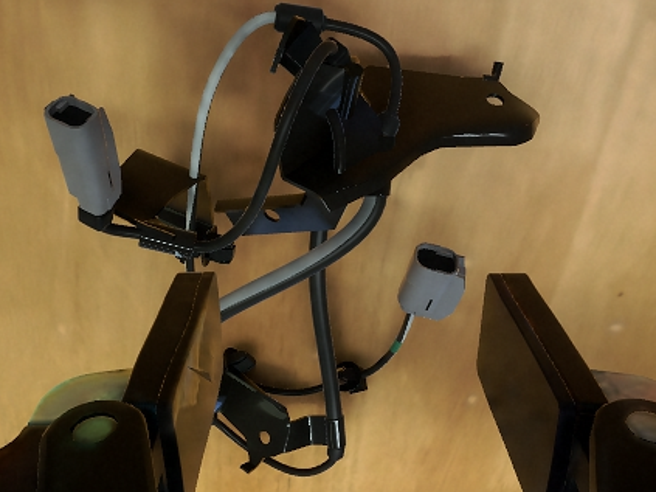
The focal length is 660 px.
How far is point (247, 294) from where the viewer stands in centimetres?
23.3

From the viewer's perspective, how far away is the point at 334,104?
0.212m

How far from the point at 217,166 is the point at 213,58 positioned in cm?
4.8

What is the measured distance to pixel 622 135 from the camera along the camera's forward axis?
0.293 metres

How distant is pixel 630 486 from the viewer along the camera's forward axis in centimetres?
6.8

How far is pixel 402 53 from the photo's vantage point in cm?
27.4

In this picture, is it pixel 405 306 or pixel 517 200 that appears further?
pixel 517 200

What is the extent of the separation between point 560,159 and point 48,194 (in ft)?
0.761

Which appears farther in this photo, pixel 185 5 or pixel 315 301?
pixel 315 301

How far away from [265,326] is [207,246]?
0.118m

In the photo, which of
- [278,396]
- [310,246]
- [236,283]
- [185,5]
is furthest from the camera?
[278,396]

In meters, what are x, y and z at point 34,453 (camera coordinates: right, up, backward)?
(-0.035, -0.025, -0.078)

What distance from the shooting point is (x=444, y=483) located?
389 millimetres

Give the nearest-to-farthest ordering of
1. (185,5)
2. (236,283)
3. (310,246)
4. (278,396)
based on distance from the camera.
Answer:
(185,5)
(310,246)
(236,283)
(278,396)

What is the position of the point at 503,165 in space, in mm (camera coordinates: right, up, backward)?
(79, 36, -298)

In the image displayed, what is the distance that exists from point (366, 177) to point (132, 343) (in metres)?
0.179

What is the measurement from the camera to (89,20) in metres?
0.263

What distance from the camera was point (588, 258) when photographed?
1.056 ft

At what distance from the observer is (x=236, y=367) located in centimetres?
33.0

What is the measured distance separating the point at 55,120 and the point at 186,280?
0.085 m

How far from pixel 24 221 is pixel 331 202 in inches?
6.59

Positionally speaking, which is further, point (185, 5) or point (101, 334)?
point (101, 334)

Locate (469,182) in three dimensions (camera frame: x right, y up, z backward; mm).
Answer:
(64, 29, -301)
